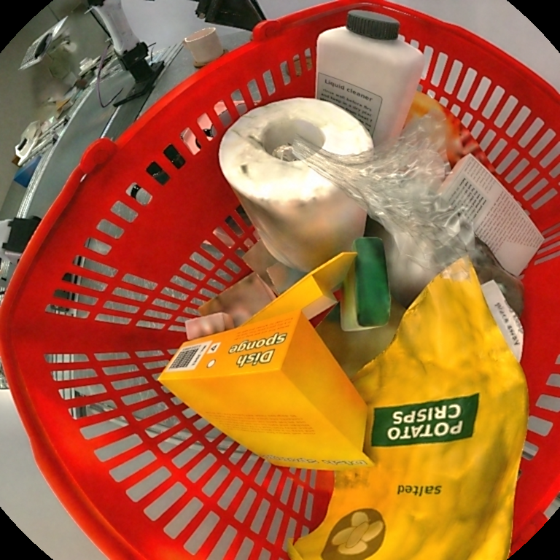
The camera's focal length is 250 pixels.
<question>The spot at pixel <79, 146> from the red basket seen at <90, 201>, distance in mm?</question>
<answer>735</answer>
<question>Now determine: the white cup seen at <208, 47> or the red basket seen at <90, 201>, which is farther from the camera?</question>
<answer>white cup</answer>
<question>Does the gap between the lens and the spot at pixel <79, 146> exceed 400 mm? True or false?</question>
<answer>true</answer>
